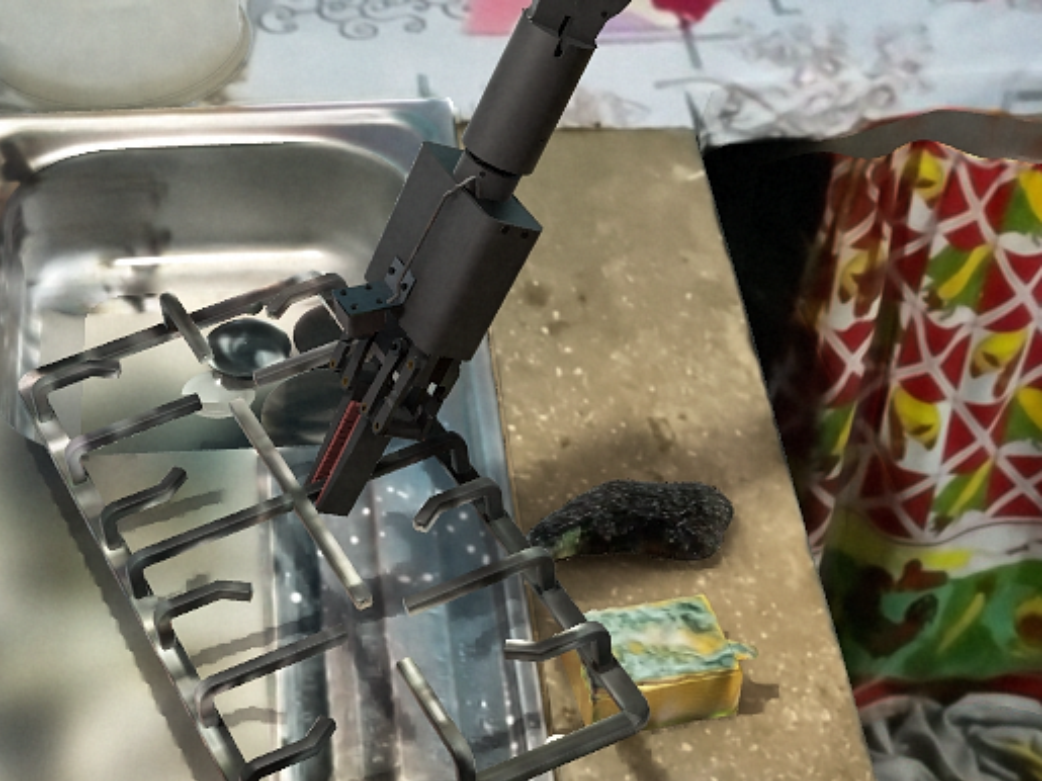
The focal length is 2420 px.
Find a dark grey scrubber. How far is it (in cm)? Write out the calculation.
Pixel: (569, 533)
Endpoints: (542, 519), (732, 519)
Size in pixels = 732 - 542 = 190 px
True size ≈ 13.2 cm
Distance from the camera = focal length · true size / size in pixels = 2420 · 13.2 / 190 = 168.1 cm
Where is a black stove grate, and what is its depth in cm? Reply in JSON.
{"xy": [533, 559], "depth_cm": 144.2}
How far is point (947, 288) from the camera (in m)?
2.236
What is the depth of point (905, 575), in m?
2.474
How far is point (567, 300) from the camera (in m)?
1.869
